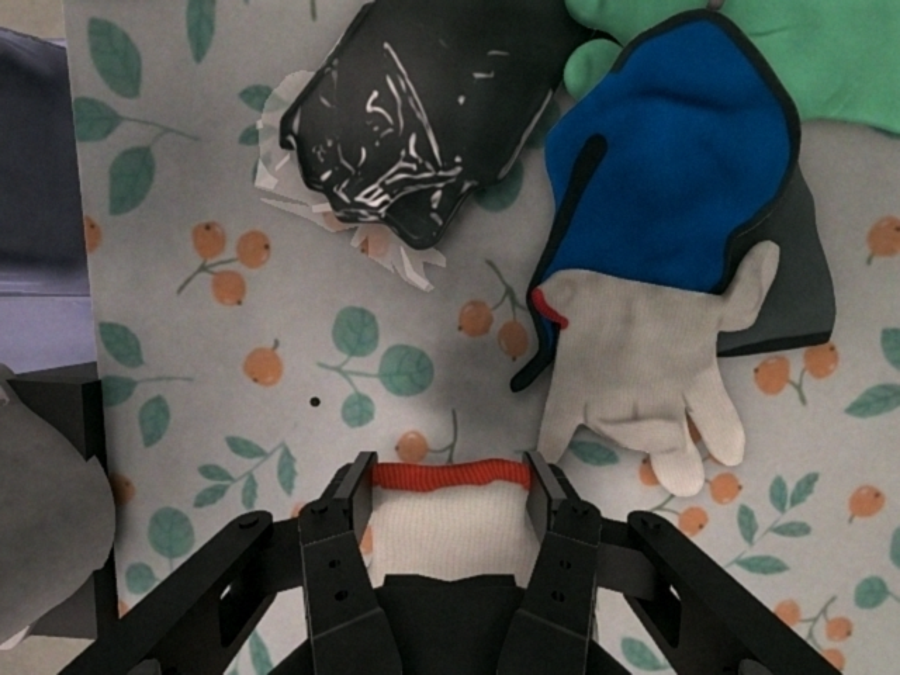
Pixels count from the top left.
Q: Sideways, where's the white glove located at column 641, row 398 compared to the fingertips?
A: 114 millimeters right.
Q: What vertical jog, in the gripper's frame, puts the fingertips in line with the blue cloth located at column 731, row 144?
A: 156 millimeters up.
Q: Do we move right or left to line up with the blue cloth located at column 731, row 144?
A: Right.
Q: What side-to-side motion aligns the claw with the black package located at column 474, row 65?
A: 13 millimeters right.
